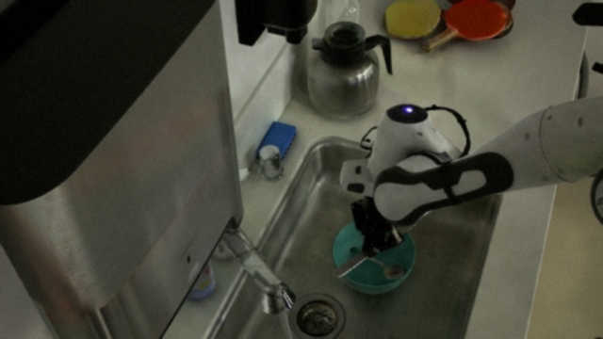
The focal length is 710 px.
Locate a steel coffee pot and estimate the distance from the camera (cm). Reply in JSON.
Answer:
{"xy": [349, 75], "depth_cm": 152.5}

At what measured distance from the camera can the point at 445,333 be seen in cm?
138.7

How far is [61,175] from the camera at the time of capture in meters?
0.546

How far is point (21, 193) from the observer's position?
534 mm

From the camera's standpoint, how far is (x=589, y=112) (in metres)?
0.903

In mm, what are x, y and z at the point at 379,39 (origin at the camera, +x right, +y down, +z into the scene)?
(169, -283, 1529)

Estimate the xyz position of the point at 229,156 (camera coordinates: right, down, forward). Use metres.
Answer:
(-0.088, -0.015, 0.859)

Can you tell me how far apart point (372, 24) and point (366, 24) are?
15mm

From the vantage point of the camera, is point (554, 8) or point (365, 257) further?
point (554, 8)

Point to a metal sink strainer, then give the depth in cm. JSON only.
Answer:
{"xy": [321, 324], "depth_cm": 145.6}

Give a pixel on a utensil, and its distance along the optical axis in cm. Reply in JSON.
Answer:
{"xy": [356, 259], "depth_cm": 140.9}

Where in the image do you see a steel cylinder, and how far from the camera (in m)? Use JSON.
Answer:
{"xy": [272, 162], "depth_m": 1.450}

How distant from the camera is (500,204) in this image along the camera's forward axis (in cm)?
143.5

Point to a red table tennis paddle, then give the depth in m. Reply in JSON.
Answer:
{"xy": [467, 19], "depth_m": 1.805}

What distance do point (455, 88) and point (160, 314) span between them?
1.093 m

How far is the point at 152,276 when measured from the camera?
740 mm

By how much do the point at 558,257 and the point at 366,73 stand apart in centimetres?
121.8

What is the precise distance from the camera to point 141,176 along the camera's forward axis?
2.158ft

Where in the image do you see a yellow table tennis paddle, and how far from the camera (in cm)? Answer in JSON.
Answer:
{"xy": [416, 16], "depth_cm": 182.2}

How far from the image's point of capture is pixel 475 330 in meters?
1.243

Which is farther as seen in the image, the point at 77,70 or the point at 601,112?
the point at 601,112

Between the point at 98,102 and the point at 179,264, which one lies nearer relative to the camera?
the point at 98,102

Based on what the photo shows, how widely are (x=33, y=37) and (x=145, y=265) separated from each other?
0.811 feet
